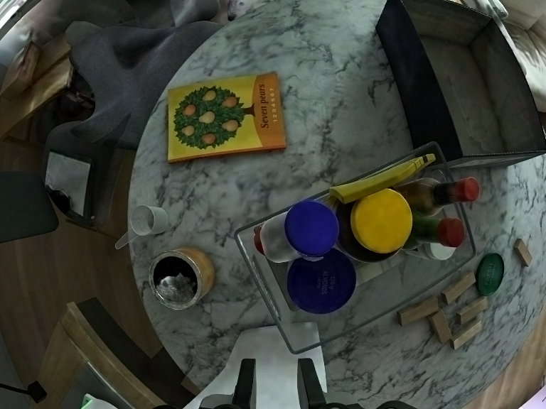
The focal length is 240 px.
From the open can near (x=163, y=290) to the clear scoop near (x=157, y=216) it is 10.9 cm.
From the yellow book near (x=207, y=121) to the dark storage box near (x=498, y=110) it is 59.9 cm.
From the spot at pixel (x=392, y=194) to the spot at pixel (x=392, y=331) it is 28.7 cm.
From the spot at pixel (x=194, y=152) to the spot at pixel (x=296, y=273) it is 24.1 cm.
